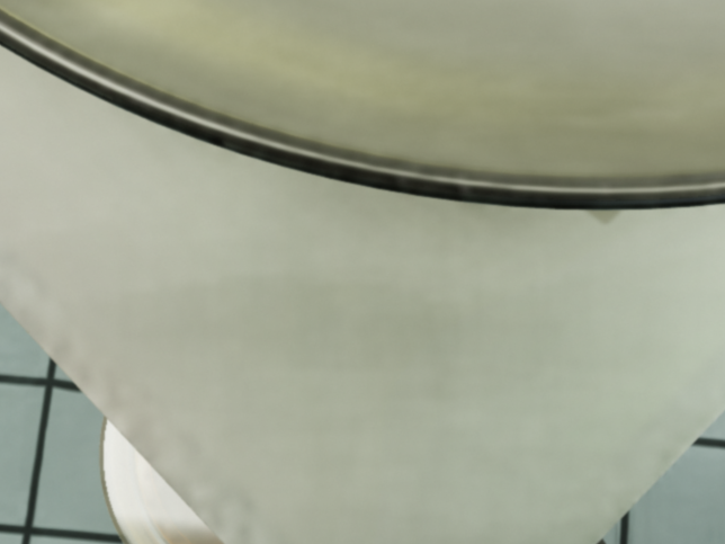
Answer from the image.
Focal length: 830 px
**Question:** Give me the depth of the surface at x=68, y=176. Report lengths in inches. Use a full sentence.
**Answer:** The camera sees the surface at x=68, y=176 at a depth of 5.4 inches.

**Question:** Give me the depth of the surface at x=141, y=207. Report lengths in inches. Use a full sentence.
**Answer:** The camera sees the surface at x=141, y=207 at a depth of 5.3 inches.

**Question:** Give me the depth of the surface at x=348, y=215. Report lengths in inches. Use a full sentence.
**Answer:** The camera sees the surface at x=348, y=215 at a depth of 5.2 inches.

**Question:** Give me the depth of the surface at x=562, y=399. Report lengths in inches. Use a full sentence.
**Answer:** The camera sees the surface at x=562, y=399 at a depth of 5.0 inches.

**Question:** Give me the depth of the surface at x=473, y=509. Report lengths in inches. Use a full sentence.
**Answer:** The camera sees the surface at x=473, y=509 at a depth of 4.9 inches.

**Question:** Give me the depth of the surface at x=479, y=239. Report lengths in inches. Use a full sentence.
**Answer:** The camera sees the surface at x=479, y=239 at a depth of 5.1 inches.

